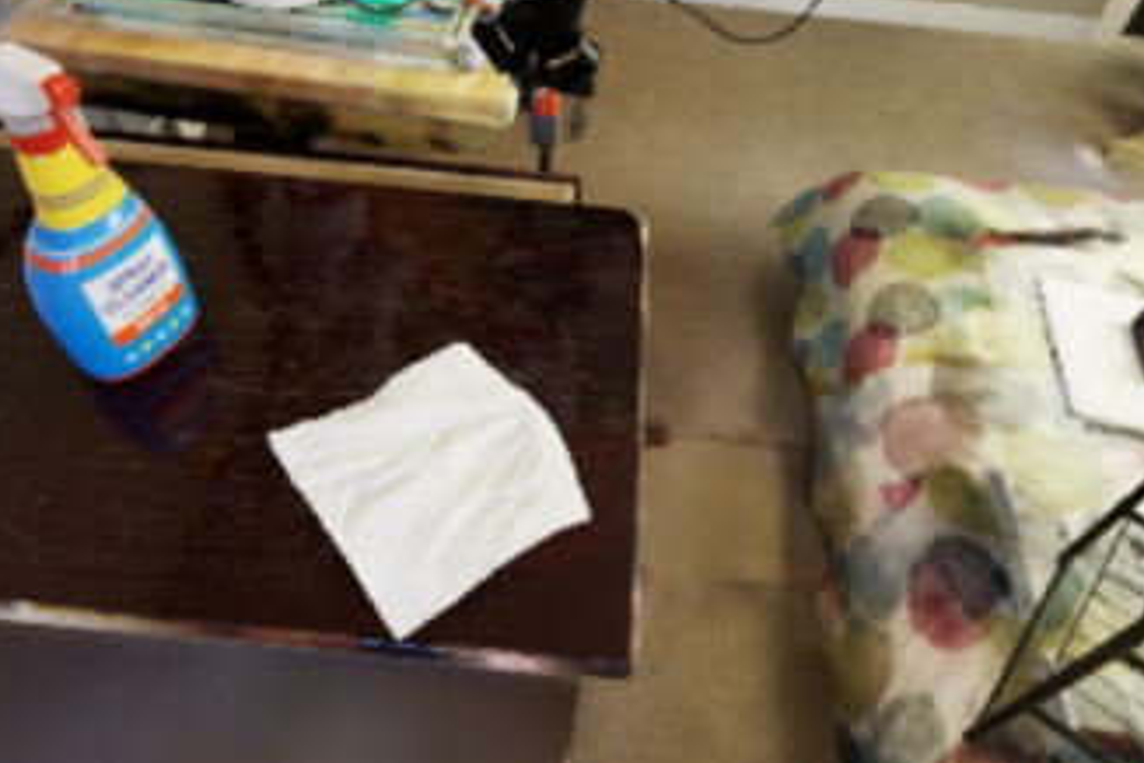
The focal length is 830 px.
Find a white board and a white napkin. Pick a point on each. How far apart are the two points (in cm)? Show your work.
White board: pixel (1086, 334), depth ≈ 130.4 cm
White napkin: pixel (474, 442), depth ≈ 67.1 cm
Difference in the image plane ≈ 89.5 cm
Depth difference = 130.4 − 67.1 = 63.3 cm
Total distance = √(difference in the image plane² + depth difference²) = √(89.5² + 63.3²) = 109.6 cm
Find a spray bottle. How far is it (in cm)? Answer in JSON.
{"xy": [96, 218], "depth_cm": 60.9}
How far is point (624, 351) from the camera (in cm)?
75.0
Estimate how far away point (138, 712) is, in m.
0.761
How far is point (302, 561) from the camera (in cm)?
60.3
